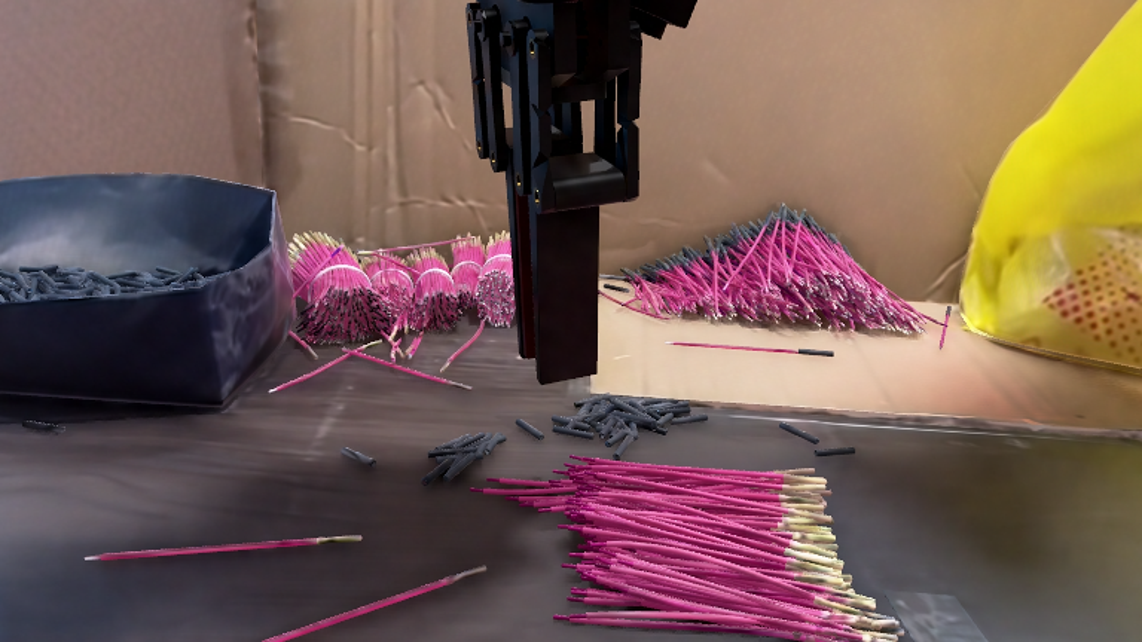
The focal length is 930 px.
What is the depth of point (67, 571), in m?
0.318
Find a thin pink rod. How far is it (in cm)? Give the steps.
Location: (824, 517)
Opposite edges: (584, 472), (832, 519)
Size in the image = √((832 − 584)² + (519 − 472)²) = 252 px
True size ≈ 9.1 cm
Distance from the camera = focal length × true size / size in the image = 930 × 9.1 / 252 = 33.6 cm
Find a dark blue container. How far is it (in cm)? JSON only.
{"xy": [125, 234], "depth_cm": 55.5}
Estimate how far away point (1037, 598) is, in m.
0.327
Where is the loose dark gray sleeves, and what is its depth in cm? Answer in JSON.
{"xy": [655, 409], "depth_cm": 46.0}
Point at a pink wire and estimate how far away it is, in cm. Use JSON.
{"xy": [384, 602], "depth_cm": 30.5}
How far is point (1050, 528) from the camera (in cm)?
37.3
